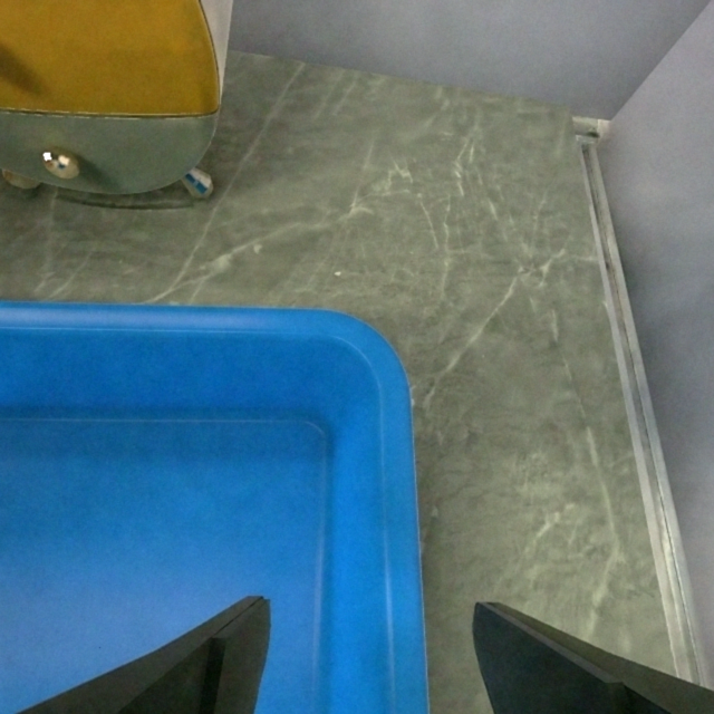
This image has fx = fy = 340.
From the camera, how far is pixel [83, 21]? Roughly is fine.
0.18 meters
Which way is pixel [259, 223] from the fingertips, left or right, and how far? Roughly is fine.
0.10 meters to the left
Looking down the gripper's axis, how far ahead of the tips is pixel [259, 223]? Roughly is fine.
0.28 meters
Looking down the gripper's axis, how far ahead of the tips is pixel [204, 85]? Roughly is fine.
0.20 meters
